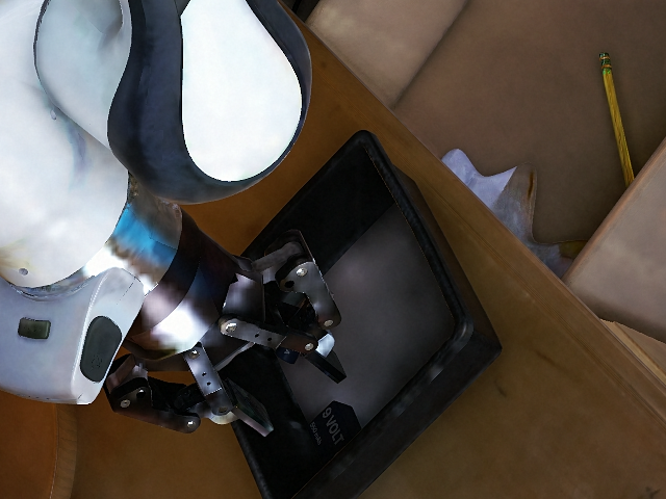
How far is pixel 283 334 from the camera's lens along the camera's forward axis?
4.436ft

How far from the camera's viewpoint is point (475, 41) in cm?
171.8

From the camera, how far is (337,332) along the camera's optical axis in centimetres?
149.4

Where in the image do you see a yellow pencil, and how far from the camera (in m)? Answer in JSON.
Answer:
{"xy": [628, 163], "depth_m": 1.579}

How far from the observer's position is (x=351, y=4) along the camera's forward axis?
168.8 centimetres

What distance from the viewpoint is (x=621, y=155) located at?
1582 mm

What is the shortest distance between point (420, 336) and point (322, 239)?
9.9cm

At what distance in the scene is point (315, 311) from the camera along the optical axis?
1.354 meters

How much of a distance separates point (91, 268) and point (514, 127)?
50.7 cm

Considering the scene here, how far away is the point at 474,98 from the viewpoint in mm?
1702

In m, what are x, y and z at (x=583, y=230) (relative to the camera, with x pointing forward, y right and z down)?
(1.596, 0.159, -0.012)

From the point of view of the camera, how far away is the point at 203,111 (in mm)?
1115

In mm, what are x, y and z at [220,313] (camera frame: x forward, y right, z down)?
(1302, -59, 33)

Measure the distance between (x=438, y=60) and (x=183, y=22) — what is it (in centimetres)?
65.2

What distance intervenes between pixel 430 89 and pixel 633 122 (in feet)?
0.622

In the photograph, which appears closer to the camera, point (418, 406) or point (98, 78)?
point (98, 78)

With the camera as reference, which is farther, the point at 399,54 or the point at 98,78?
the point at 399,54

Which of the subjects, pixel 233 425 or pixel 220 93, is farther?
pixel 233 425
